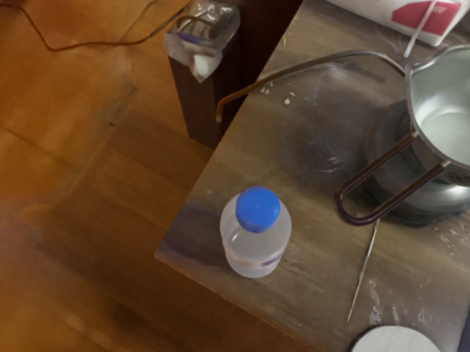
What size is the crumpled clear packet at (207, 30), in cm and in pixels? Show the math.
Actual size ~ 16.7 cm
Edges: (180, 63), (229, 4)
Apparent size = sqrt((229 - 180)**2 + (63 - 4)**2) = 77 px
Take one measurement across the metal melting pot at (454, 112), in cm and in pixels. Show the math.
Actual size ~ 11.9 cm
Edges: (428, 58), (463, 186)
Apparent size = sqrt((463 - 428)**2 + (186 - 58)**2) = 133 px
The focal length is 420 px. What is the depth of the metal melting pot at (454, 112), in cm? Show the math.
Depth = focal length * actual size / apparent size = 420 * 11.9 / 133 = 37.6 cm
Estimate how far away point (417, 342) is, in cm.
42.2
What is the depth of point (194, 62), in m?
0.79
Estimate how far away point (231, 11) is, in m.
0.91
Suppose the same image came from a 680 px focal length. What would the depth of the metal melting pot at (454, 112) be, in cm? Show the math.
Depth = focal length * actual size / apparent size = 680 * 11.9 / 133 = 60.8 cm
